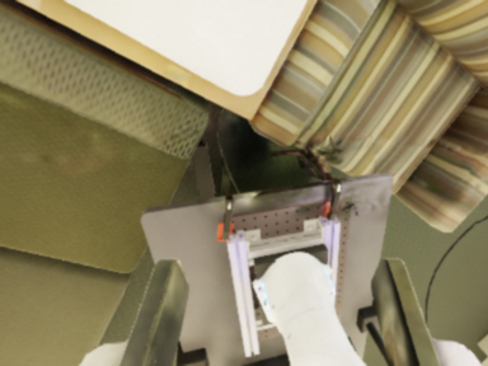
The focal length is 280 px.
| pixel (320, 364) left/right from fingers (millimetres) | right by 65 |
| pixel (352, 364) L/R of the fingertips | right |
| pixel (352, 364) approach depth from the gripper tips (millimetres) | 67 |
